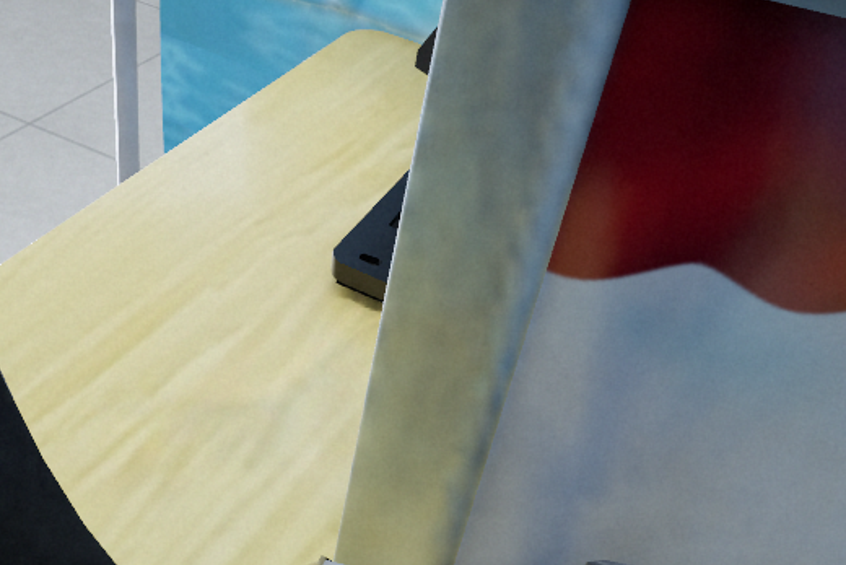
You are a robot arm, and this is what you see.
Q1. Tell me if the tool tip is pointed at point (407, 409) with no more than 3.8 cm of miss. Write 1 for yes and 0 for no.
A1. 1

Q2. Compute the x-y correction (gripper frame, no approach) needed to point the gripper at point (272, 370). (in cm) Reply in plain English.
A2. The gripper should go 6.7 cm to the left and 12.5 cm down.

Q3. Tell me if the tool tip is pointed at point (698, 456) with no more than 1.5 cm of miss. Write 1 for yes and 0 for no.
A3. 0

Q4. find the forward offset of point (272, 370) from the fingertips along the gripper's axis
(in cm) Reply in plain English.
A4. 22.5 cm along the approach axis.

